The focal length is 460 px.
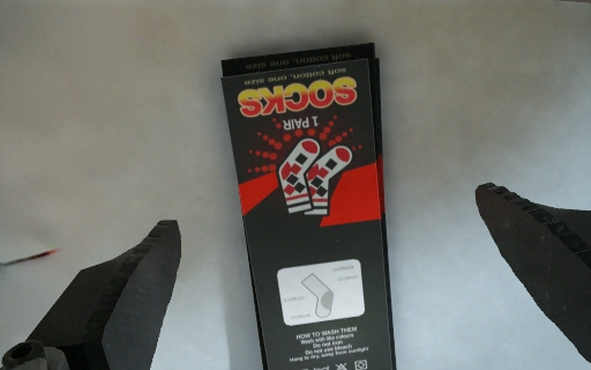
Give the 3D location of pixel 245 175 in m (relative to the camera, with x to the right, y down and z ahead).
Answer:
(-0.023, -0.005, 0.213)

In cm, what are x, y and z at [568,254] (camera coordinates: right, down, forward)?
(5.0, 1.3, 8.6)

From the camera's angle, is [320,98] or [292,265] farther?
[292,265]

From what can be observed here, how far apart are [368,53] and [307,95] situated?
0.104ft

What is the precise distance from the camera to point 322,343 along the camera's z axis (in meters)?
0.239

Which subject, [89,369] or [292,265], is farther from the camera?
[292,265]

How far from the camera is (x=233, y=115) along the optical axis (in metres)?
0.206

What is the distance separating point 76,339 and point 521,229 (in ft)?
0.299

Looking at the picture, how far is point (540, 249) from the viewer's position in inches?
3.75

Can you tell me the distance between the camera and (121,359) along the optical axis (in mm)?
82

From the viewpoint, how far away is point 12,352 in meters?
0.068

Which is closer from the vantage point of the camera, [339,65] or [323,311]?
[339,65]

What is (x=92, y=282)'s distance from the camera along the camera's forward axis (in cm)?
9.4

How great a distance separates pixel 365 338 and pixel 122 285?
0.177 meters

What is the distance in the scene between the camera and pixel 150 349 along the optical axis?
9.6cm

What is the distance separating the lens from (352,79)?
202 millimetres
